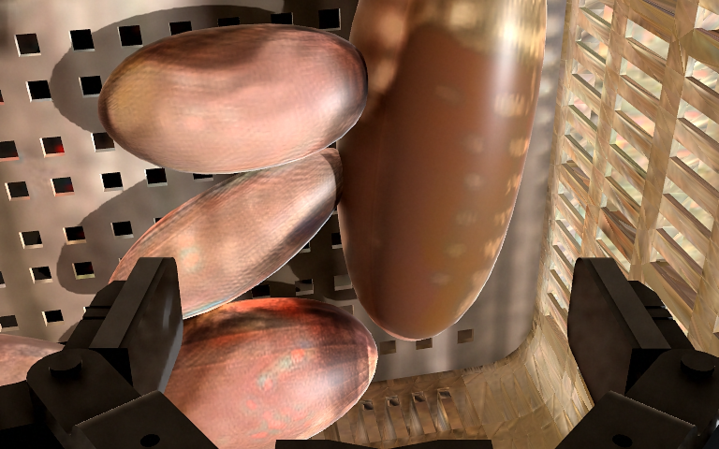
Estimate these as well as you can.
Query: From where the camera sits, does the point at [396, 310] lie nearer than the point at [285, 144]? Reply YES or NO.
Result: NO.
Query: What's the camera depth reading for the oval unpeeled sweet potato at [188, 123]? Report lengths in centimeters.
Result: About 27.4 centimetres.
Query: What is the distance between the camera and the point at [402, 341]? Report lengths in centimeters.
Result: About 39.9 centimetres.
